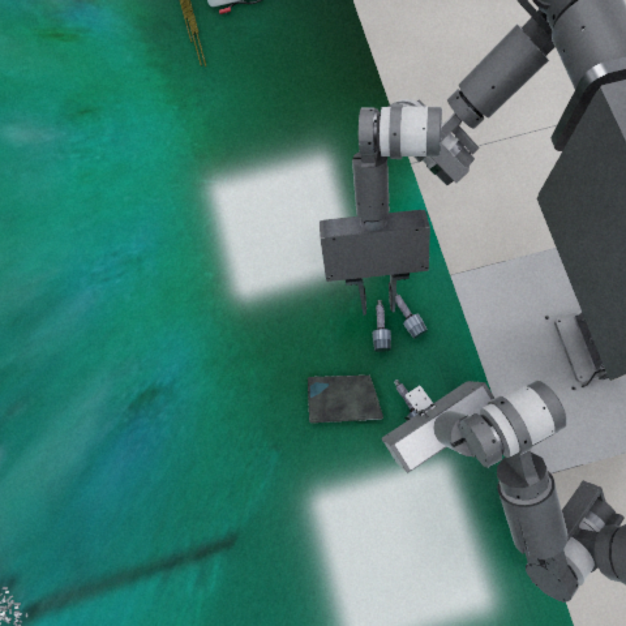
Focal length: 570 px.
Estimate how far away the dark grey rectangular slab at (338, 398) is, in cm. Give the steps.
Physical size ≈ 11.8 cm
Opposite edges: (308, 400), (376, 396)
Size in the image = √((376 - 308)² + (400 - 396)²) = 68 px
Distance = focal length · physical size / size in the image = 570 · 11.8 / 68 = 98.9 cm
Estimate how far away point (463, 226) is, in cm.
189.0
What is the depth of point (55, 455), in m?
0.979
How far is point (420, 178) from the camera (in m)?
1.947
